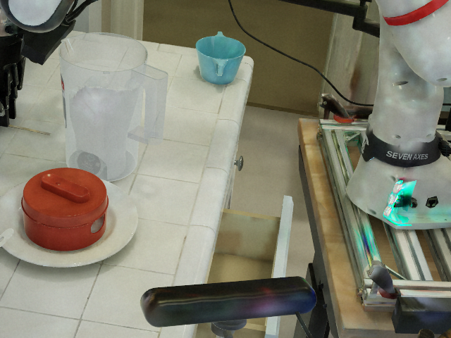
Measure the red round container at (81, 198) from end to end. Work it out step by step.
Physical size ≈ 11.7 cm
Opposite edges: (22, 209), (106, 209)
Size in the image = 106 − 22 = 84 px
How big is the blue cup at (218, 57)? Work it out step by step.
Physical size ≈ 9.0 cm
Opposite edges: (196, 49), (239, 66)
Size in the image = √((239 − 196)² + (66 − 49)²) = 46 px
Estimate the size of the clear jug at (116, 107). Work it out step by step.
Physical size ≈ 23.0 cm
Opposite edges: (111, 33), (121, 178)
Size in the image = √((121 − 111)² + (178 − 33)²) = 145 px
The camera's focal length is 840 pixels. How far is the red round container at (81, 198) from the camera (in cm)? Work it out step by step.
Distance from the camera = focal length × physical size / size in the image = 840 × 11.7 / 84 = 117.0 cm
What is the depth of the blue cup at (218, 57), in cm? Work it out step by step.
Distance from the camera = focal length × physical size / size in the image = 840 × 9.0 / 46 = 164.3 cm
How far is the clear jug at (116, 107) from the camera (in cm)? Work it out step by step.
Distance from the camera = focal length × physical size / size in the image = 840 × 23.0 / 145 = 133.2 cm
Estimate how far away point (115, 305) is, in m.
1.121
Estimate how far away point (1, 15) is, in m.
1.284
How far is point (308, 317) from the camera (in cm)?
165.9
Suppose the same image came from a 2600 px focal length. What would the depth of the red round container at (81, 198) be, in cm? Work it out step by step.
Distance from the camera = focal length × physical size / size in the image = 2600 × 11.7 / 84 = 362.1 cm
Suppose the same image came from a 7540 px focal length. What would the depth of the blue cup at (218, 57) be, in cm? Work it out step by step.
Distance from the camera = focal length × physical size / size in the image = 7540 × 9.0 / 46 = 1475.2 cm
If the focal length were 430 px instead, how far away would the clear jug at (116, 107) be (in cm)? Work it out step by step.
Distance from the camera = focal length × physical size / size in the image = 430 × 23.0 / 145 = 68.2 cm
